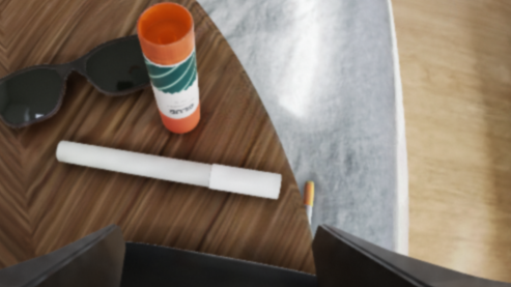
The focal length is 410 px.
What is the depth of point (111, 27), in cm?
30.4
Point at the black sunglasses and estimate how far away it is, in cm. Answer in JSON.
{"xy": [18, 89], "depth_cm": 26.1}
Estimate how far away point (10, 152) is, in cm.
27.0
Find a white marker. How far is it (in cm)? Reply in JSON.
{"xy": [196, 173], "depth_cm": 25.0}
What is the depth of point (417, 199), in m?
1.24
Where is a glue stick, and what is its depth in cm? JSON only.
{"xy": [164, 59], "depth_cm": 18.6}
